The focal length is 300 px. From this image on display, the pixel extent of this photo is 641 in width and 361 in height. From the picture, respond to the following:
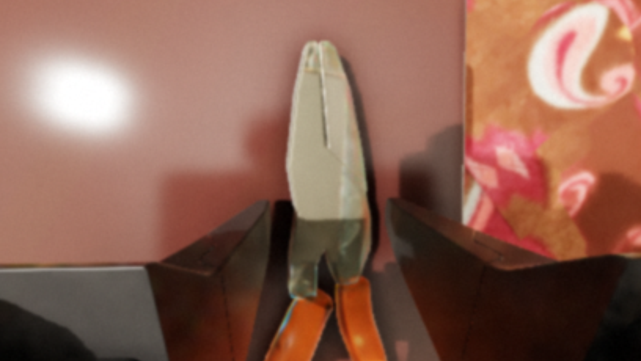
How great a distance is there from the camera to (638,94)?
0.23 meters

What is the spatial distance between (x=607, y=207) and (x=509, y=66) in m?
0.13

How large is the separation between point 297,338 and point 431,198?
7.4cm

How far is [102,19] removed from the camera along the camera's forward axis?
101 mm

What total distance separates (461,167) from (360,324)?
0.07 meters

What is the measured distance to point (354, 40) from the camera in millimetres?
114

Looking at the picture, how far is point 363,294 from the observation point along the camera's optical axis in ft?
0.37

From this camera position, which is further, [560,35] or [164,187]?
[560,35]

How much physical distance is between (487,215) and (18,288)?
25.3 centimetres

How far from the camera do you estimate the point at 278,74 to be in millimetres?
112

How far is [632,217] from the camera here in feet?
0.81

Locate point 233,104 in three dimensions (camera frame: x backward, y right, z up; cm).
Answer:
(-11.1, -3.4, 2.9)

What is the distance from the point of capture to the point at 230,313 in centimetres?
6.5

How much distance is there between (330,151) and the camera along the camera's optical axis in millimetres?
106

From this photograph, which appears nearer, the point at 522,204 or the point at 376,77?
the point at 376,77

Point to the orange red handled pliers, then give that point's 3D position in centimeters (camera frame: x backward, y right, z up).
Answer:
(310, 157), at (-10.5, -0.4, 0.8)

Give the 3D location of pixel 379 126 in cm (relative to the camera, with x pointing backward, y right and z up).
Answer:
(-11.9, 2.2, 2.1)

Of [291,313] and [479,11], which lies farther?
[479,11]
